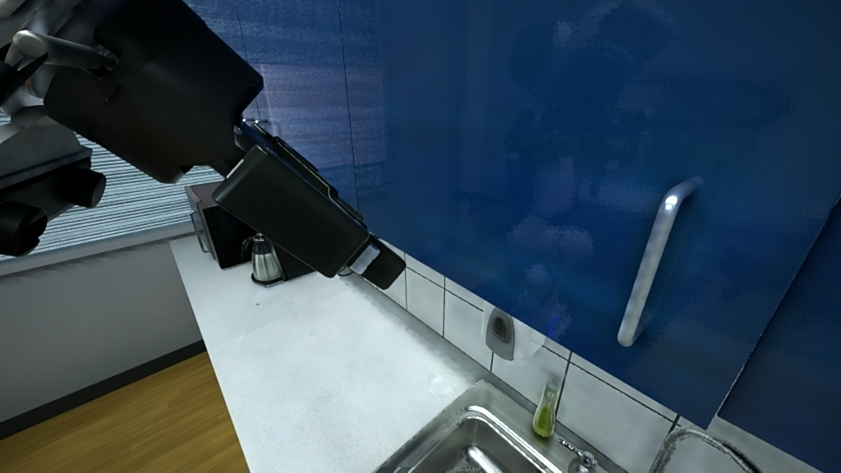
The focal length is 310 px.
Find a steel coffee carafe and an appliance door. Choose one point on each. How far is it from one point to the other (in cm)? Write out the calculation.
Steel coffee carafe: at (264, 256), depth ≈ 136.4 cm
Appliance door: at (193, 196), depth ≈ 154.3 cm
Offset across the image ≈ 53.0 cm
Depth offset = 154.3 - 136.4 = 17.9 cm
Total distance = √(offset across the image² + depth offset²) = √(53.0² + 17.9²) = 55.9 cm
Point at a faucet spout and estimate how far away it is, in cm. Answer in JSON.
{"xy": [717, 441], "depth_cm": 43.8}
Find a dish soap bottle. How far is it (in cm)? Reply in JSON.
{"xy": [547, 421], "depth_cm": 74.0}
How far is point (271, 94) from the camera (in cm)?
65.4
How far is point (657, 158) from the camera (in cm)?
18.3
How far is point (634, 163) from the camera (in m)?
0.193
